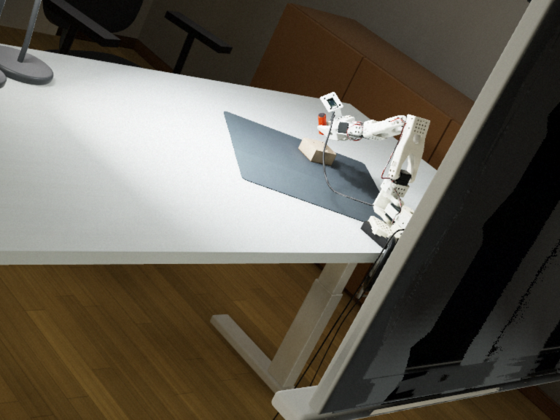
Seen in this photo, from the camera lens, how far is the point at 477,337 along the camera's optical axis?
1.520 metres

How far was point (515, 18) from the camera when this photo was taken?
12.628 ft

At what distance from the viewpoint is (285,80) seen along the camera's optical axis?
4.033 m

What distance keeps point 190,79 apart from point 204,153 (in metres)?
0.480

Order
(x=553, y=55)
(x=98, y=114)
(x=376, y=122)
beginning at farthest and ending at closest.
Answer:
(x=376, y=122)
(x=98, y=114)
(x=553, y=55)

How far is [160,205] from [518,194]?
734 millimetres

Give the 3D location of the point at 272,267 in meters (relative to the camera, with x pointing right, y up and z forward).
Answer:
(-0.028, -0.215, 3.780)

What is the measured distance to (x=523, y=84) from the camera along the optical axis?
119.6 cm

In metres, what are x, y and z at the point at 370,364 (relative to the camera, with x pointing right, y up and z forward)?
(0.120, -0.206, 1.357)

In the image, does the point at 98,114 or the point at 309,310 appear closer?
the point at 98,114

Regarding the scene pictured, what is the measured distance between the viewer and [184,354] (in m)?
2.997

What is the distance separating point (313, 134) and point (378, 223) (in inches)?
21.32

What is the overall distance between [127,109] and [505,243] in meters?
1.069

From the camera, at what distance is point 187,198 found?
194.1 cm

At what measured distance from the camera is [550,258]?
153.9 centimetres

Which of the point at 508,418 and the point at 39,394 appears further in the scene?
the point at 508,418

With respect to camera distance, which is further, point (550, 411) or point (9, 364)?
point (550, 411)

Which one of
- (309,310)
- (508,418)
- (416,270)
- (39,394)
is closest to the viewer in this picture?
(416,270)

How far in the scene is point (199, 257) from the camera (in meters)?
1.770

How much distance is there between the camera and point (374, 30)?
4.307 m

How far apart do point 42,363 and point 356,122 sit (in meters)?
1.038

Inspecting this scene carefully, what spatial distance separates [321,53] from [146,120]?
70.84 inches

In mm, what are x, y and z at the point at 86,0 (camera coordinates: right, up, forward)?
(-626, 678, 3304)
